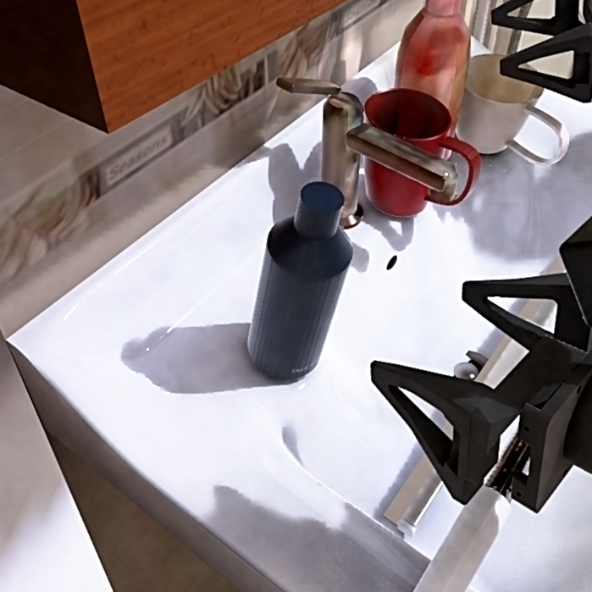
From the viewpoint of this photo, the brownish metal tap at (348,146) is 23 in away.
In the real scene, the point at (546,256) and the brownish metal tap at (348,146) are separated by 12 in, point to point.
Looking at the point at (477,328) and the point at (572,445), the camera sits closer to the point at (572,445).
The camera sees the dark blue bottle at (283,320) at a depth of 20 in.
